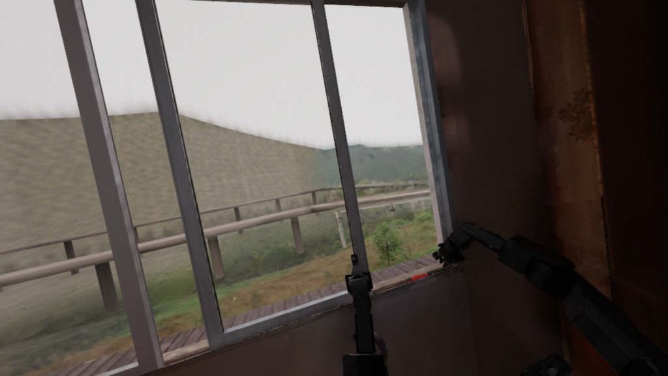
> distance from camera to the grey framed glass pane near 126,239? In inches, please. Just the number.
27.0
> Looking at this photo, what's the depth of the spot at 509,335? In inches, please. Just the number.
44.1
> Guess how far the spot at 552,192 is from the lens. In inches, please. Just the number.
45.1
